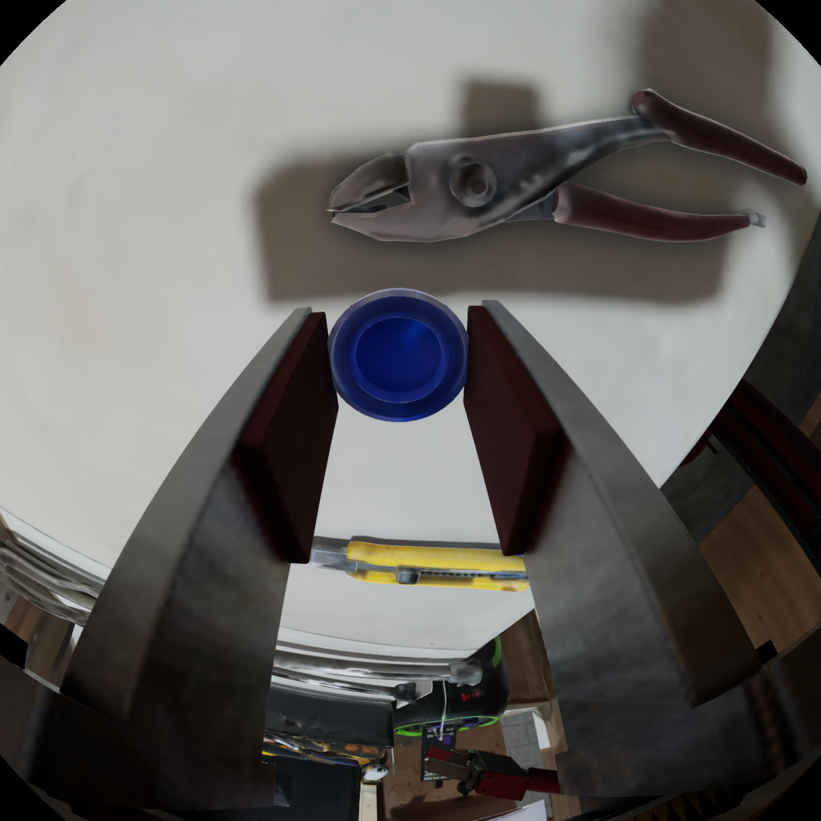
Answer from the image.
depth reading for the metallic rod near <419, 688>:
386 mm.
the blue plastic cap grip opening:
29 mm.
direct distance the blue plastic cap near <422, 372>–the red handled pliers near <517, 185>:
81 mm.
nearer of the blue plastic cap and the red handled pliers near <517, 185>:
The blue plastic cap.
